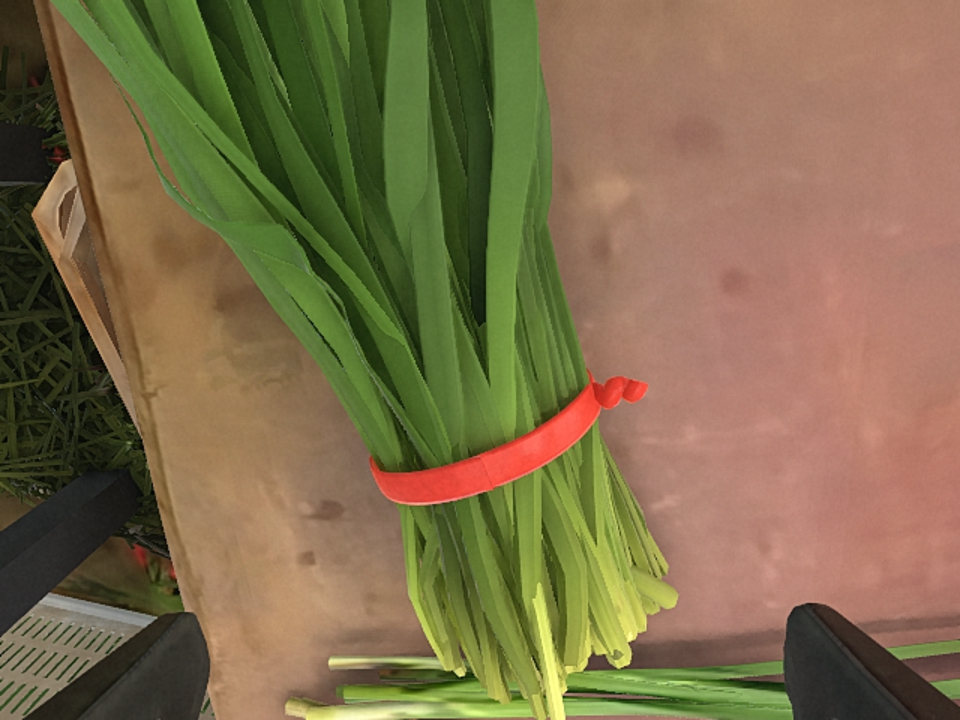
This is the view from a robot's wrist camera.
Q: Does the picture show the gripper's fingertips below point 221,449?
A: Yep.
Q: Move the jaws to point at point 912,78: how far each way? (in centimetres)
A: Approximately 13.5 cm right and 7.3 cm up.
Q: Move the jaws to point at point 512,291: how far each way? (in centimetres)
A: Approximately 0.5 cm right and 2.8 cm up.
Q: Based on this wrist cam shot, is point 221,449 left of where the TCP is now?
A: yep
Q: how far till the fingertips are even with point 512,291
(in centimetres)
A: 7.8 cm more.
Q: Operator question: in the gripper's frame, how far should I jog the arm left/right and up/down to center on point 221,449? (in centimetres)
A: It's 10.3 cm left and 5.5 cm down.
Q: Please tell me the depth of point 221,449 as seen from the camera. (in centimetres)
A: Somewhere near 23.3 cm.
